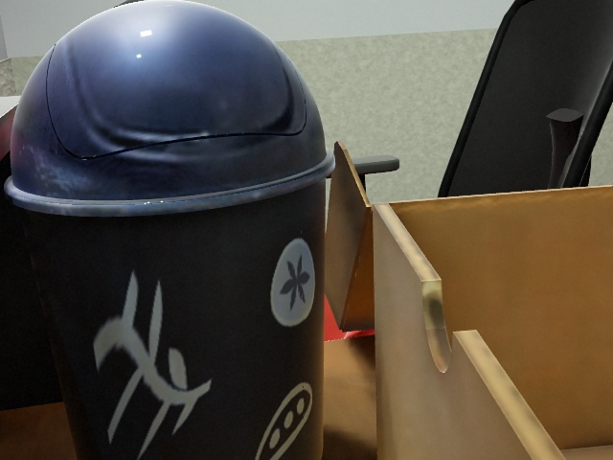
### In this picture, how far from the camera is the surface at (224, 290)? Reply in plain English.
The depth is 27.9 cm.

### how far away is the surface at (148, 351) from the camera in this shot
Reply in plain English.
Somewhere near 28.2 cm.

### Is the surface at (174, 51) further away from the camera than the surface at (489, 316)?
No.

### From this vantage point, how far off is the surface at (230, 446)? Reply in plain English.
I'd estimate 30.1 cm.

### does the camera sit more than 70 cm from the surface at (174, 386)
No.

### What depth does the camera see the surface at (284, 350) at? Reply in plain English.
Close to 30.3 cm.

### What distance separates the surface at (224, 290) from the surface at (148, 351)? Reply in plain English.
About 3.7 cm.

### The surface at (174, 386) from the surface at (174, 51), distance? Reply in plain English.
They're about 12.5 cm apart.

